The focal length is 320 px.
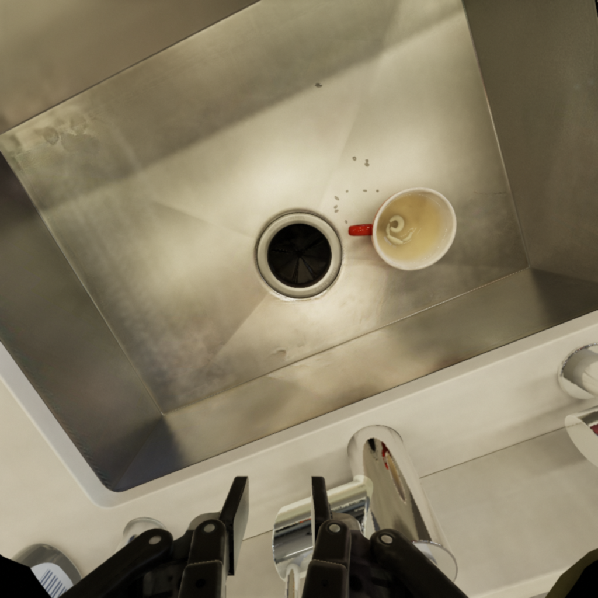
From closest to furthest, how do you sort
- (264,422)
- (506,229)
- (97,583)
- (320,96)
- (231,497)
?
(97,583)
(231,497)
(264,422)
(320,96)
(506,229)

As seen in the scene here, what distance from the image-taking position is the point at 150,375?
0.464 m

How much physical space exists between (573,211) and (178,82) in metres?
0.454

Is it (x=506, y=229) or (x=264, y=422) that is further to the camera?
(x=506, y=229)

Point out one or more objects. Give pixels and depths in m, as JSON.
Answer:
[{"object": "red mug", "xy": [431, 220], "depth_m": 0.370}]

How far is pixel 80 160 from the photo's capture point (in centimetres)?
39.4

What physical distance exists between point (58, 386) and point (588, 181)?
0.561 m

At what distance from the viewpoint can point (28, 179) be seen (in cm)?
39.6

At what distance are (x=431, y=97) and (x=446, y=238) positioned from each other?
0.171 meters

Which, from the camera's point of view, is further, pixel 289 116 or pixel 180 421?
pixel 180 421

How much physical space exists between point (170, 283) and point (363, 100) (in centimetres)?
33.8

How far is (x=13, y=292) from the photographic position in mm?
329

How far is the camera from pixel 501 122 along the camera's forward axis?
1.227 ft

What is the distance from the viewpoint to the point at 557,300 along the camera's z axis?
13.13 inches

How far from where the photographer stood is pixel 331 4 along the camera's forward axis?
0.356 metres

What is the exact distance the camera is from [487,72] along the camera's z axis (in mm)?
363

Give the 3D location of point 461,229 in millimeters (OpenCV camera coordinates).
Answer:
(213, -92, 421)

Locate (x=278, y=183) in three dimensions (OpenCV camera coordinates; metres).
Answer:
(-0.027, -0.148, 0.409)
